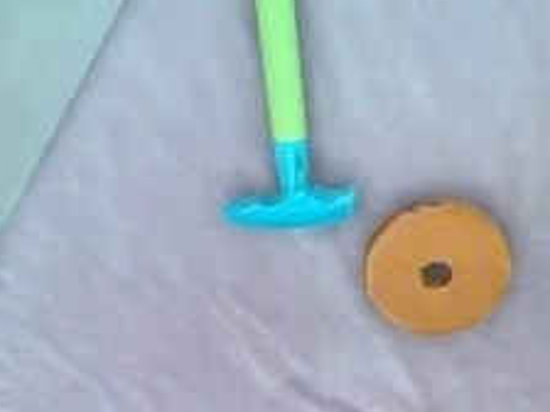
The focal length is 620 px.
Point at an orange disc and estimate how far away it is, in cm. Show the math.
Pixel: (406, 241)
Edges: (363, 267), (510, 267)
Span in pixels = 510 - 363 = 147 px
Actual span: about 8.7 cm
Distance = focal length * actual span / span in pixels = 620 * 8.7 / 147 = 36.7 cm
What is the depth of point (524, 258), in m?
0.378
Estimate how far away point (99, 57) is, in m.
0.327
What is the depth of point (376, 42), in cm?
31.8
